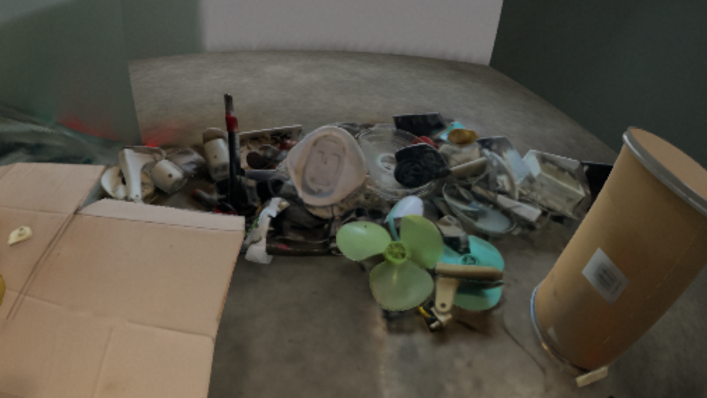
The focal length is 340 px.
the pinkish lid located at (329, 159) measured width:
27.5 centimeters.
greater camera distance (the cardboard drum, the cardboard sheet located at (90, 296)):
The cardboard drum.
the green fan blade located at (405, 278)–the cardboard sheet located at (90, 296) distance:
86.1 centimeters.
